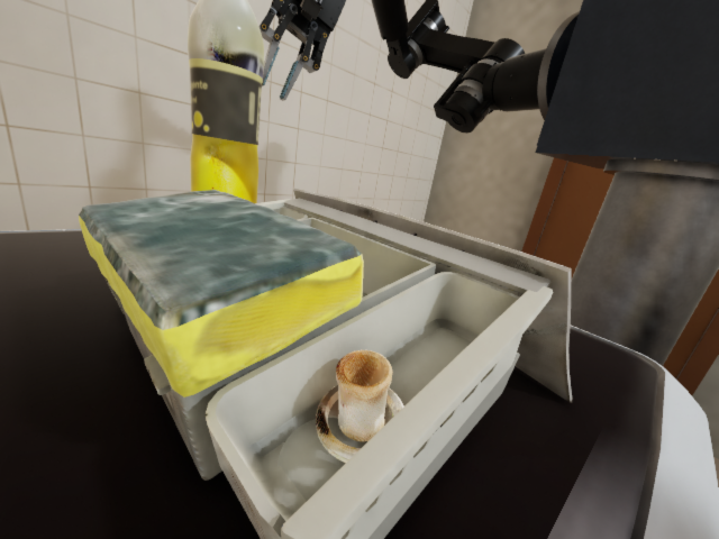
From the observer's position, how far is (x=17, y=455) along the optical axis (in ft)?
0.336

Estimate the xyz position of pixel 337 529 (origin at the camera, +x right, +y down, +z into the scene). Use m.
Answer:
(-0.004, 0.045, 0.053)

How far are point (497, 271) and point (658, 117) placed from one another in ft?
1.233

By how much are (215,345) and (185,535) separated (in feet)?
0.197

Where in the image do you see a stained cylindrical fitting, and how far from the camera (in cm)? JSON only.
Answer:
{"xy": [369, 398], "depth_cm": 9.3}

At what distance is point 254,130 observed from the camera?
269 mm

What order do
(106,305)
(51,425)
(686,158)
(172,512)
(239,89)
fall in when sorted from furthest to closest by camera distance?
1. (686,158)
2. (239,89)
3. (106,305)
4. (51,425)
5. (172,512)

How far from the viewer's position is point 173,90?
3.438ft

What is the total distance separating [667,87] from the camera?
338 mm

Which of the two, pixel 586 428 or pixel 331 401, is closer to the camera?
pixel 331 401

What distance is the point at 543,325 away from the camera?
0.160 metres

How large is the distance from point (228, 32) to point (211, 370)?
257 millimetres

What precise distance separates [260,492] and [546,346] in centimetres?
15.9

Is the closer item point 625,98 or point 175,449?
point 175,449

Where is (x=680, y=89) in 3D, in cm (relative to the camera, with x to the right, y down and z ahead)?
(34.2, -19.2, 32.9)

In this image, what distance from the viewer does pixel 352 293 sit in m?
0.113

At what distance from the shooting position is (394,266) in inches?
6.92

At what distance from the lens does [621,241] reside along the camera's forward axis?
39.3 cm
